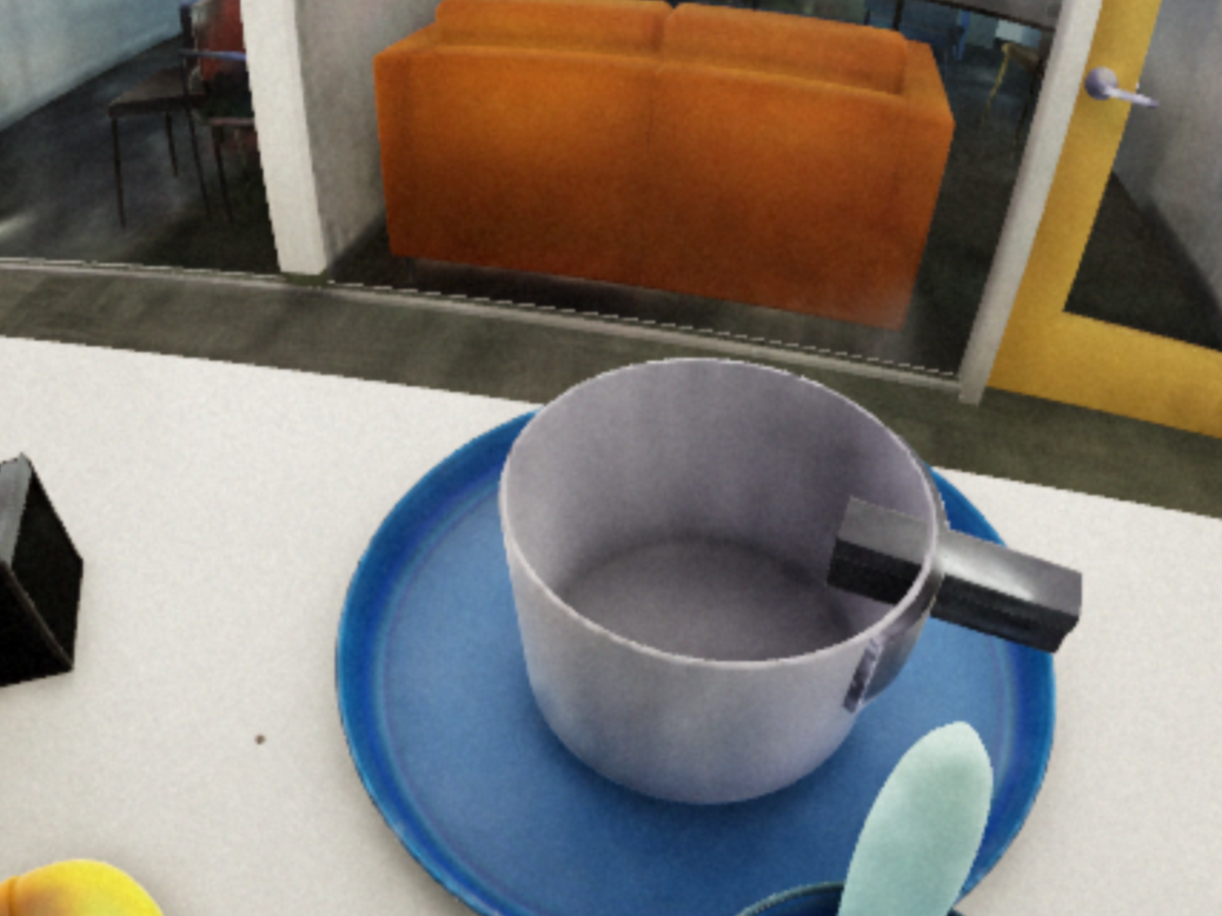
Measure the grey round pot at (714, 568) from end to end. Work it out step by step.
Actual span ≈ 12.7 cm
Edge pixels: (526, 661), (925, 466)
Span in the image = √((925 - 526)² + (661 - 466)²) = 444 px
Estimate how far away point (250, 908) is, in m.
0.217
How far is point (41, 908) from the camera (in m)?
0.176
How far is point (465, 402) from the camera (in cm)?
39.1
